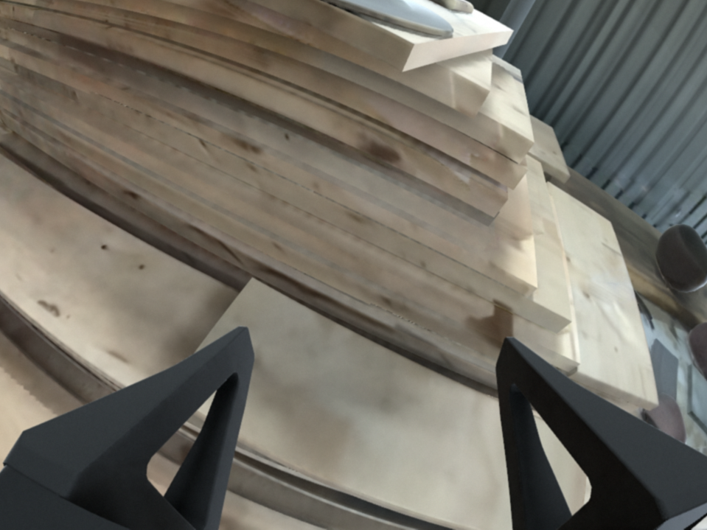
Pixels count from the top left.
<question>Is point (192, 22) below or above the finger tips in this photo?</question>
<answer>Above.</answer>
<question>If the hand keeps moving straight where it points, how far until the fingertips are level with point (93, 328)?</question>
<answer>Approx. 63 mm.</answer>
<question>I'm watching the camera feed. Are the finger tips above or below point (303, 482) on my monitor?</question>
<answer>Above.</answer>
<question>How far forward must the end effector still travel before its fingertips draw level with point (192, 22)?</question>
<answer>Approx. 178 mm.</answer>
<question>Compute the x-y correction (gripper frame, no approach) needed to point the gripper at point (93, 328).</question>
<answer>Left by 196 mm / down by 69 mm.</answer>
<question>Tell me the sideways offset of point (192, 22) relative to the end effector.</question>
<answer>Left by 137 mm.</answer>
